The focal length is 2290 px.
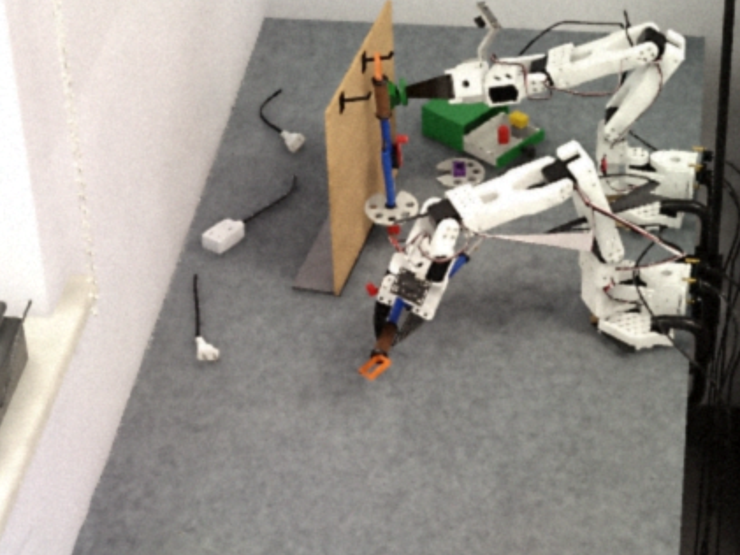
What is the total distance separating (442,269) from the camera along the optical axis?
245.8cm

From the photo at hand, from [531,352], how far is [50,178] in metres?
0.66

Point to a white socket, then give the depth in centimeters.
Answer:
(224, 241), 277.7 centimeters

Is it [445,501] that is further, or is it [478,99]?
[478,99]

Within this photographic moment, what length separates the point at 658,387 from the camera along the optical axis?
2.55 m

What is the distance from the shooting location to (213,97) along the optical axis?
9.612 ft

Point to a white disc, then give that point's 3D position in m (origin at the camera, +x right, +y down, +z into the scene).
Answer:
(456, 167), at (0.109, -0.139, 2.904)

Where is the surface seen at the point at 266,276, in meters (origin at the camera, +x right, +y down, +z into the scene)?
(-0.124, -0.001, 2.745)

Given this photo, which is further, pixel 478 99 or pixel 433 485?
pixel 478 99

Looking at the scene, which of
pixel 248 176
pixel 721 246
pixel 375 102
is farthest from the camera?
pixel 721 246

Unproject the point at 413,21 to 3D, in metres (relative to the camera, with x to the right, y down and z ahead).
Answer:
(0.062, -0.360, 3.223)

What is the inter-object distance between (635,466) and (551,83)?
0.52m

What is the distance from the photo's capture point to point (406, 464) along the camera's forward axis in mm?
2463

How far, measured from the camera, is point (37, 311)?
2234mm

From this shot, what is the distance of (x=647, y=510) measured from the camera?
2.39m

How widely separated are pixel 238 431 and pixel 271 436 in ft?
0.13

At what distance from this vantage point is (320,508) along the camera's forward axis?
2.41 meters

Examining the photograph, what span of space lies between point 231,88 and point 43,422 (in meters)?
0.99

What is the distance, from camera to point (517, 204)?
2455 mm
